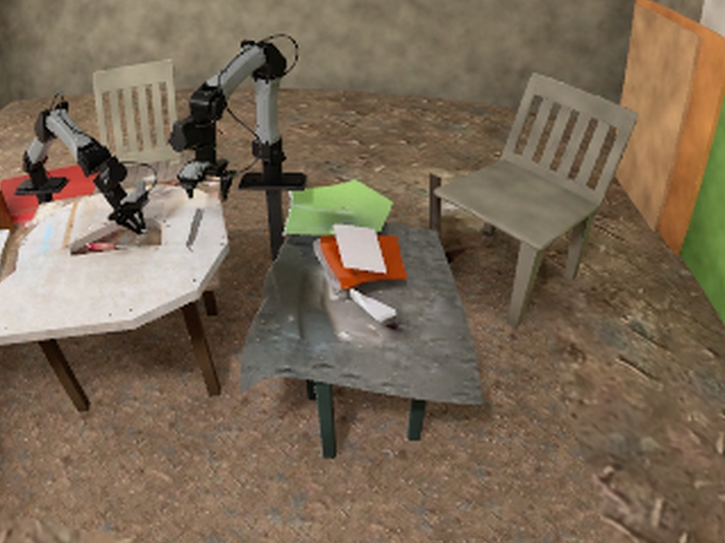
### I want to know how far the grey chair at 542,205 is from the camera. In meters, please.
~1.89 m

### Quick one: the spot at pixel 553,189 or the spot at pixel 14,339, which is farther out from the camera?
the spot at pixel 553,189

### Depth-wise, which is further back, the spot at pixel 453,196 or the spot at pixel 53,221?
the spot at pixel 453,196

### How far off is the spot at pixel 223,103 from whoever took this picture (meters)?
~1.20 m

### How far does the spot at pixel 53,221 sit from the grey chair at 542,205 (meters)?
~1.71 m

### At what distance from the camera does the spot at pixel 201,228 appear (meters)?
~1.38 m

